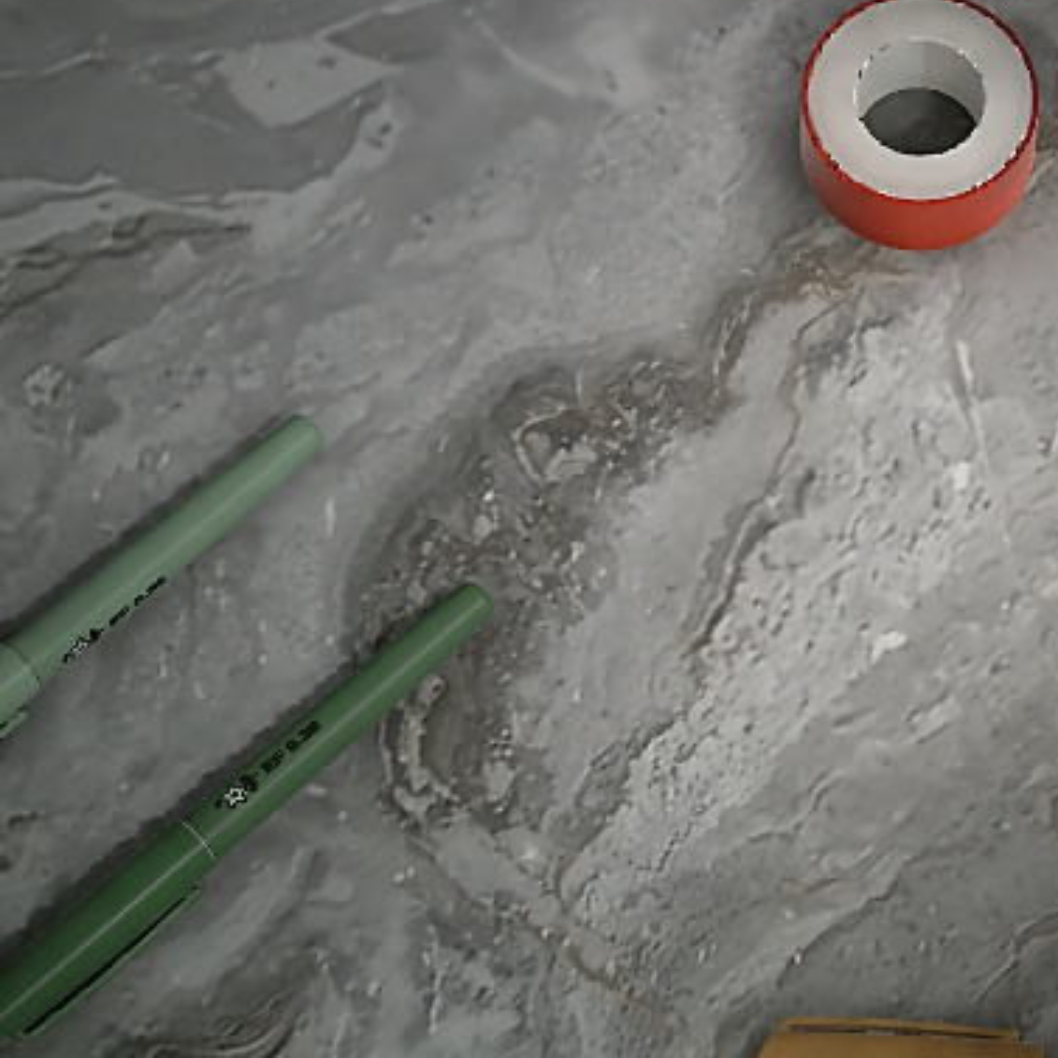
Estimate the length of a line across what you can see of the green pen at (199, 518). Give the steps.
True size ≈ 7.9 cm
Edges: (25, 664), (313, 424)
Size in the image = √((313 - 25)² + (664 - 424)²) = 375 px
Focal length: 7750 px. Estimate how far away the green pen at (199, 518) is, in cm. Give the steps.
Distance from the camera = focal length · true size / size in the image = 7750 · 7.9 / 375 = 163.3 cm
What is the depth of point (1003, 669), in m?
1.608
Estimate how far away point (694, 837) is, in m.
1.591
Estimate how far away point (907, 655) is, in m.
1.608
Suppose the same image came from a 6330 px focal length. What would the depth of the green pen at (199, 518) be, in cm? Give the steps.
Distance from the camera = focal length · true size / size in the image = 6330 · 7.9 / 375 = 133.4 cm
